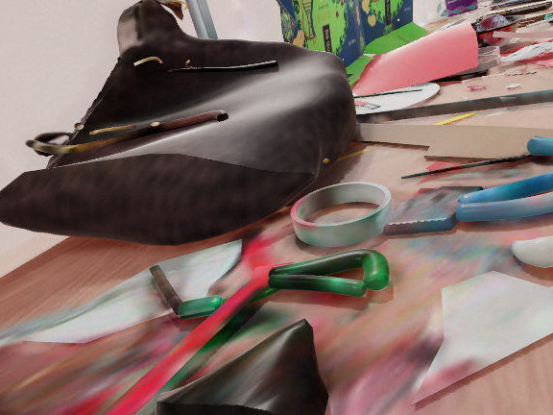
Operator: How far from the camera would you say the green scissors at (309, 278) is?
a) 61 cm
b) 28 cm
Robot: b)
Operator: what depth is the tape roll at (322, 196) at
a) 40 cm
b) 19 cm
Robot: a)
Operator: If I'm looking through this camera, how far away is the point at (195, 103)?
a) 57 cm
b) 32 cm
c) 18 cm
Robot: a)
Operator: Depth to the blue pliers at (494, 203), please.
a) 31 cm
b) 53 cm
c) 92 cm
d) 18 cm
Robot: a)
